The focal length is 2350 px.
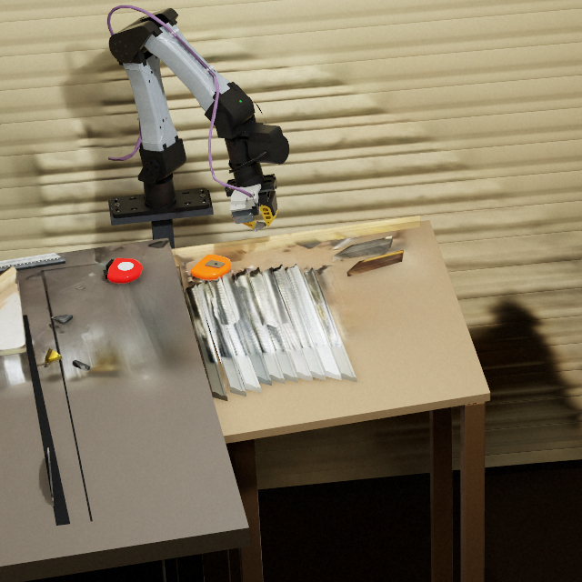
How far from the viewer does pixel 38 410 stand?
4263mm

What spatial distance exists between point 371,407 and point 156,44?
0.85 metres

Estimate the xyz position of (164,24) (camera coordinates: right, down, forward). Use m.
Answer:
(-0.246, -0.518, 4.549)

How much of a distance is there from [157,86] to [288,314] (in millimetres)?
537

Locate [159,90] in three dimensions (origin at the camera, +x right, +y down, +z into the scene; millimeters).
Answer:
(-261, -399, 4667)

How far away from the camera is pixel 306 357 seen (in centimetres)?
440.0

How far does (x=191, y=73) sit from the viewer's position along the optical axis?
178.98 inches

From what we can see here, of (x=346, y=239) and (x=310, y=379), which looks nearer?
(x=310, y=379)

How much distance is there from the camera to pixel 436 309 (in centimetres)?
454.9

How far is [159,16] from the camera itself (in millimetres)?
4611

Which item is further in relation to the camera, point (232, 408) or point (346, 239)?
point (346, 239)

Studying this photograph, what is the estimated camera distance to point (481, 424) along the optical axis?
4344 mm

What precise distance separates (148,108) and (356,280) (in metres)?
0.54

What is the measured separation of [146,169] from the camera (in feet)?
15.53

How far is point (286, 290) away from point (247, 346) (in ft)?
0.66

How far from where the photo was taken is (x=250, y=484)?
14.259ft
